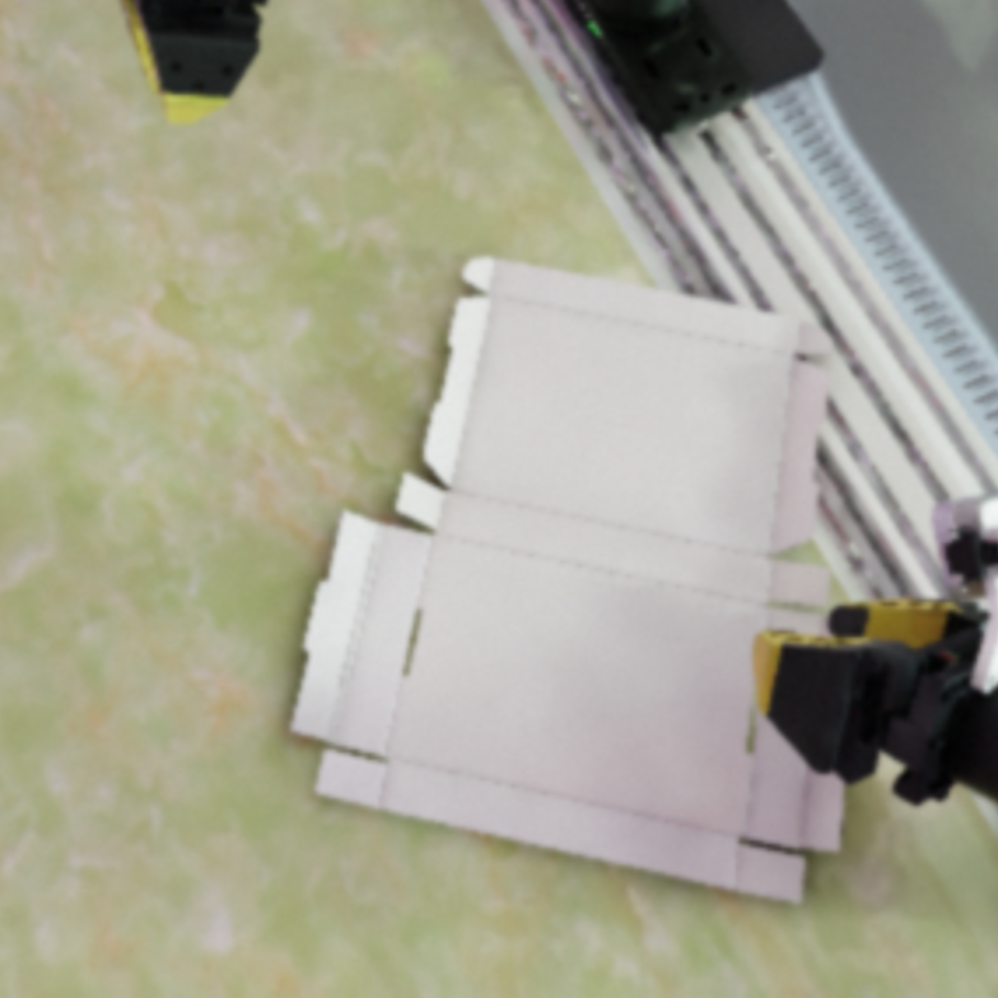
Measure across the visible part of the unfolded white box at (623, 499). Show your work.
True size ≈ 33.8 cm
Edge pixels: (549, 846), (668, 291)
Size in the image = √((668 − 549)² + (846 − 291)²) = 568 px
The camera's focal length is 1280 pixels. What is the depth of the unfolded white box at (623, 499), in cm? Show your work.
Depth = focal length × true size / size in the image = 1280 × 33.8 / 568 = 76.2 cm
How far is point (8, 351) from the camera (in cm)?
78.8
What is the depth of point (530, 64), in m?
0.895
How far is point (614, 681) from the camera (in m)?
0.714
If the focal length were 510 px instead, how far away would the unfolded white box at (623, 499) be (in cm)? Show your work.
Depth = focal length × true size / size in the image = 510 × 33.8 / 568 = 30.3 cm
